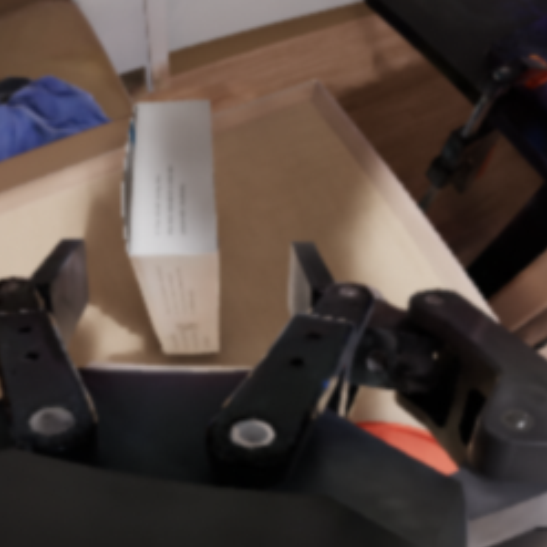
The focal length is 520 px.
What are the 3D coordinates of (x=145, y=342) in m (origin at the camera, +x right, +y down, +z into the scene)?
(-0.066, 0.037, 0.270)

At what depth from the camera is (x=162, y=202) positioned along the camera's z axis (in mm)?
168

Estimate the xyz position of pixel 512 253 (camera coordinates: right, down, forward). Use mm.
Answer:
(300, -14, 613)

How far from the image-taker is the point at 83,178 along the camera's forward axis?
305mm

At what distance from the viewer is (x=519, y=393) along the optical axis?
7.9cm

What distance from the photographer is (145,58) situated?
1.207 meters

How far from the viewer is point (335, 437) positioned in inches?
2.97

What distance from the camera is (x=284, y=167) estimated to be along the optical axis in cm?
32.5

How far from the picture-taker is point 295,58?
1436 mm

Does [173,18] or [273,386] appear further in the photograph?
[173,18]

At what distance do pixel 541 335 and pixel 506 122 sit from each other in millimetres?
907

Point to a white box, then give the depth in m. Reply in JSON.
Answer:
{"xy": [160, 129], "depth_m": 0.180}

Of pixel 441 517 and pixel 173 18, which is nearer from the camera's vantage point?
pixel 441 517

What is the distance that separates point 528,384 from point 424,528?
0.035 m

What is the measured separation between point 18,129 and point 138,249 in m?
0.385

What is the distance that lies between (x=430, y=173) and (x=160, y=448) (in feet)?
1.531

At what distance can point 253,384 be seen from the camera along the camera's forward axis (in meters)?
0.076
